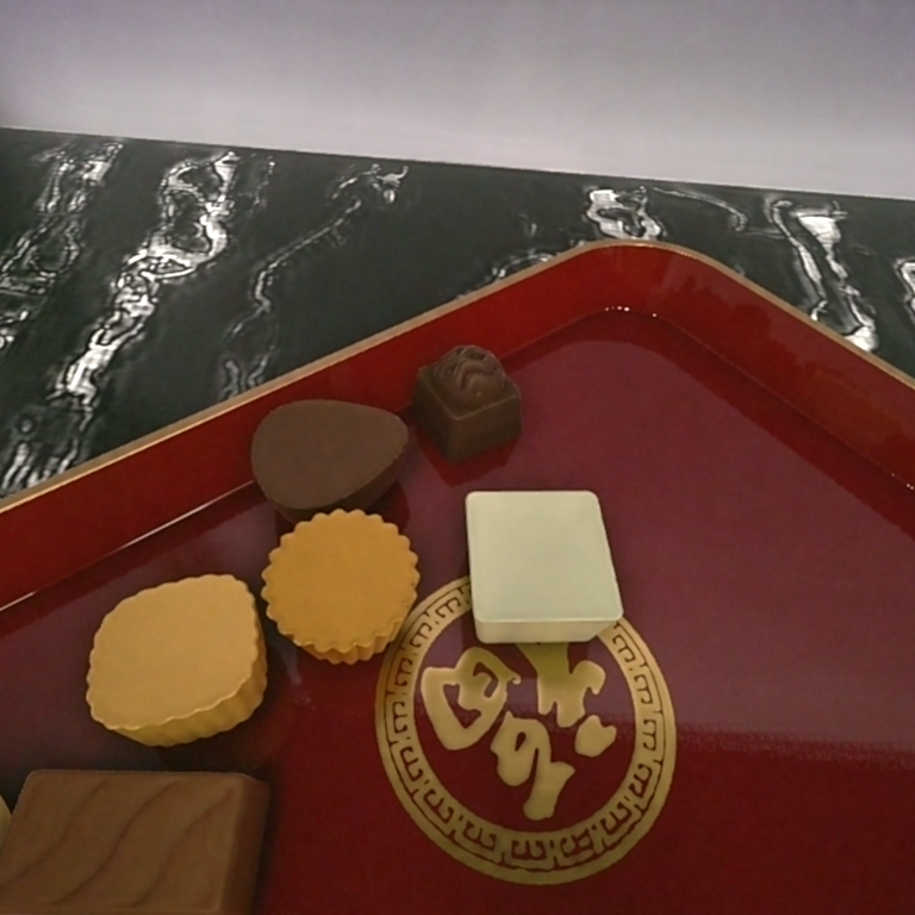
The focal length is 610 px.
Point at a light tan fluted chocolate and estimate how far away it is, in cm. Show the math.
Pixel: (217, 670)
Edge pixels: (155, 588), (193, 740)
Apparent size = √((193 - 155)² + (740 - 588)²) = 157 px
Actual size ≈ 2.7 cm
Distance from the camera = focal length · actual size / apparent size = 610 · 2.7 / 157 = 10.5 cm
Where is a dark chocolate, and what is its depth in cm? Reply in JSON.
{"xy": [450, 396], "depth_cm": 14.2}
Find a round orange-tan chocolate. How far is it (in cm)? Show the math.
Pixel: (329, 595)
Edge pixels: (303, 648), (375, 514)
Apparent size = √((375 - 303)² + (648 - 514)²) = 152 px
Actual size ≈ 2.8 cm
Distance from the camera = focal length · actual size / apparent size = 610 · 2.8 / 152 = 11.2 cm
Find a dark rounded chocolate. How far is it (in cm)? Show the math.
Pixel: (332, 465)
Edge pixels: (252, 472), (408, 439)
Apparent size = √((408 - 252)² + (472 - 439)²) = 159 px
Actual size ≈ 3.4 cm
Distance from the camera = focal length · actual size / apparent size = 610 · 3.4 / 159 = 13.0 cm
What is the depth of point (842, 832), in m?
0.103
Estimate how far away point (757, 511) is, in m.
0.144
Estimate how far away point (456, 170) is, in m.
0.249
